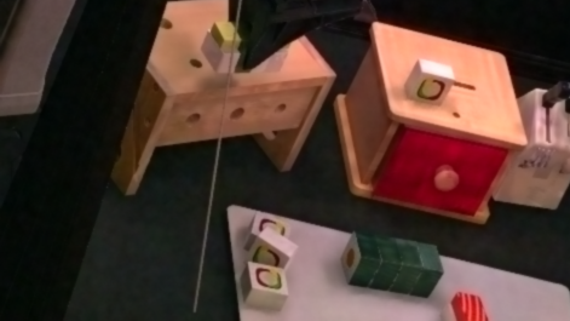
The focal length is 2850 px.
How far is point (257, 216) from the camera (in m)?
2.704
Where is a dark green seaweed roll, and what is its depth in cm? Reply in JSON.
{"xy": [420, 286], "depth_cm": 272.7}
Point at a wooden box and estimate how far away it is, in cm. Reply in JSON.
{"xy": [470, 159], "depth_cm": 282.5}
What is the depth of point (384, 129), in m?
2.815
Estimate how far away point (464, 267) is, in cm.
280.4
